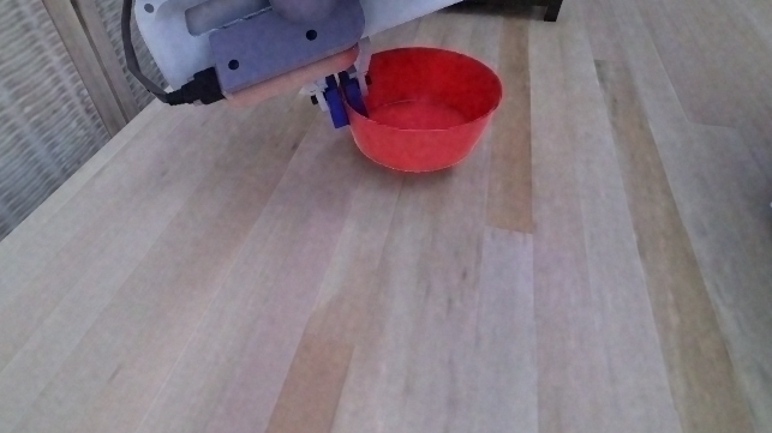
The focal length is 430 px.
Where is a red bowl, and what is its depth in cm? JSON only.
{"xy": [420, 102], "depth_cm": 37.4}
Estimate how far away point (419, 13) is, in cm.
25.7
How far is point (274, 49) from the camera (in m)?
0.228
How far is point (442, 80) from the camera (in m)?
0.360
